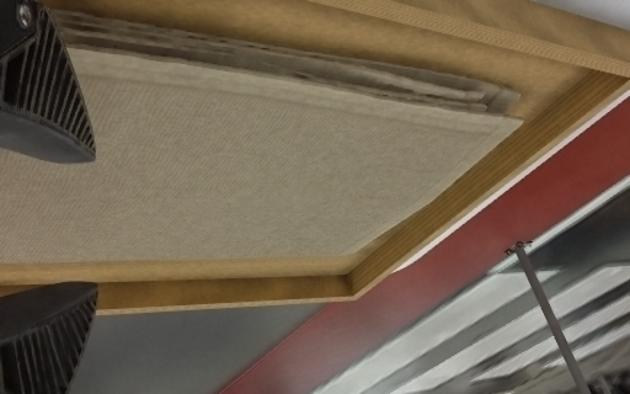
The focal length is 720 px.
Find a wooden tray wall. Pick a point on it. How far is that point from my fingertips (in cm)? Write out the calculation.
Where the fingertips would meet: at (79, 222), depth ~ 20.1 cm
Wooden tray wall: at (524, 140), depth ~ 39.6 cm
Forward = object depth - fingertip depth = 39.6 - 20.1 = 19.5 cm
Right of the fingertips ~ 18.1 cm
Down from the fingertips ~ -3.8 cm
Distance = sqrt(forward**2 + right**2 + down**2) = sqrt(19.5**2 + 18.1**2 + (-3.8)**2) = 26.9 cm
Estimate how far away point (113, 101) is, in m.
0.252
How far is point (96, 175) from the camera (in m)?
0.288
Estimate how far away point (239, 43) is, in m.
0.266
